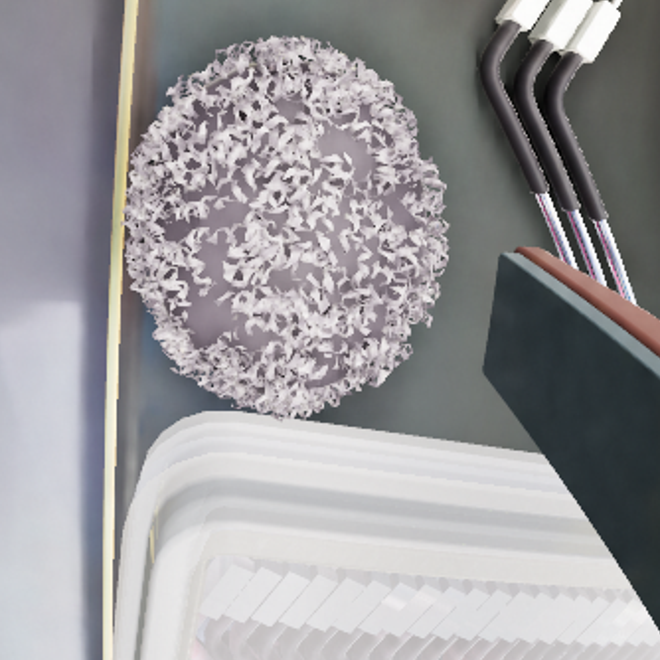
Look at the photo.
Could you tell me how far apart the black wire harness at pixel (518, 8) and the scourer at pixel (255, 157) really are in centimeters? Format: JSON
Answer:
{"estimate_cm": 8.1}
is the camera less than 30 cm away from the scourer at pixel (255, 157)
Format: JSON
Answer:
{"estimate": true}
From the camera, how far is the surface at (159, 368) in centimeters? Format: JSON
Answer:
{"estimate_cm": 18.7}
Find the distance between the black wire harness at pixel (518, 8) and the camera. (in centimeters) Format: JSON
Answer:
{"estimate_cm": 16.1}
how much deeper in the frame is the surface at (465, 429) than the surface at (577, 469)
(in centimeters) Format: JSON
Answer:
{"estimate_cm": 13.3}
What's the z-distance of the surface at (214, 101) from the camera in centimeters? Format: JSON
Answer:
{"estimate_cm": 14.5}
